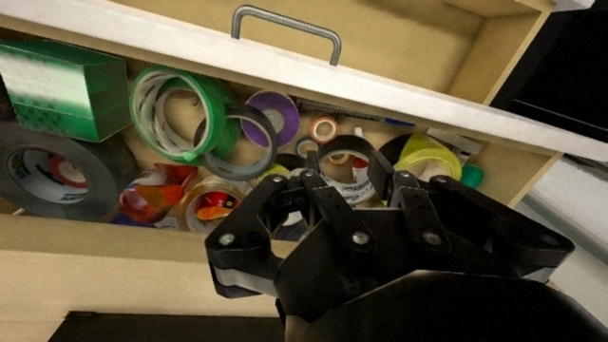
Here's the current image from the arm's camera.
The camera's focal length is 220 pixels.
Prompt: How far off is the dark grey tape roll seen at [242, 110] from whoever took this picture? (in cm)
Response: approx. 23.2cm

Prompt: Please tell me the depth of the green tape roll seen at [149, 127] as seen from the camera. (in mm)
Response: approx. 231mm

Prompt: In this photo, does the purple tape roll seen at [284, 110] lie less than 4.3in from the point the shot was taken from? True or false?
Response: false

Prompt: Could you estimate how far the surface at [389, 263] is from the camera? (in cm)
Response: approx. 7.3cm

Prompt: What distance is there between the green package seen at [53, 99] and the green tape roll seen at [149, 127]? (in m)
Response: approx. 0.076m

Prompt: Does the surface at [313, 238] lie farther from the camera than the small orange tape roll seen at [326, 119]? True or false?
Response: false

